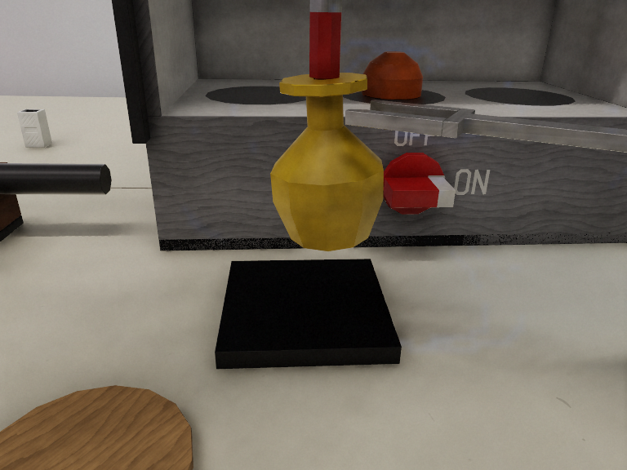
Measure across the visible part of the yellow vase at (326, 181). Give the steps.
Actual size ≈ 6.4 cm
Edges: (322, 80), (330, 251)
Apparent size = √((330 - 322)² + (251 - 80)²) = 171 px
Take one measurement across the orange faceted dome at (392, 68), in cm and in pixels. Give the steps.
Actual size ≈ 3.1 cm
Edges: (391, 99), (393, 51)
Apparent size = √((393 - 391)² + (99 - 51)²) = 48 px
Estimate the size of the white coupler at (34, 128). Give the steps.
Actual size ≈ 3.8 cm
Edges: (30, 109), (38, 147)
Apparent size = √((38 - 30)² + (147 - 109)²) = 39 px
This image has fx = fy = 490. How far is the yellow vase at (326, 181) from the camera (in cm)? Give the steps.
Depth = focal length · actual size / apparent size = 490 · 6.4 / 171 = 18.3 cm
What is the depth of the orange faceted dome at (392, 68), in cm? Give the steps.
Depth = focal length · actual size / apparent size = 490 · 3.1 / 48 = 31.6 cm
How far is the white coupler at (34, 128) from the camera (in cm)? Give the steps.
Depth = focal length · actual size / apparent size = 490 · 3.8 / 39 = 47.7 cm
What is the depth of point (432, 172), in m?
0.275
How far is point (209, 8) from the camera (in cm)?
35.8
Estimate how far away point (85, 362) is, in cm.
20.1
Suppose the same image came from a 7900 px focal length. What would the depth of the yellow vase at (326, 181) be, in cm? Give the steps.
Depth = focal length · actual size / apparent size = 7900 · 6.4 / 171 = 295.7 cm
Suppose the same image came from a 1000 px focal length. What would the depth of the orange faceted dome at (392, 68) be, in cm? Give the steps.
Depth = focal length · actual size / apparent size = 1000 · 3.1 / 48 = 64.6 cm
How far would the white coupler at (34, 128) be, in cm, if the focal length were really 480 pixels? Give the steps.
Depth = focal length · actual size / apparent size = 480 · 3.8 / 39 = 46.8 cm
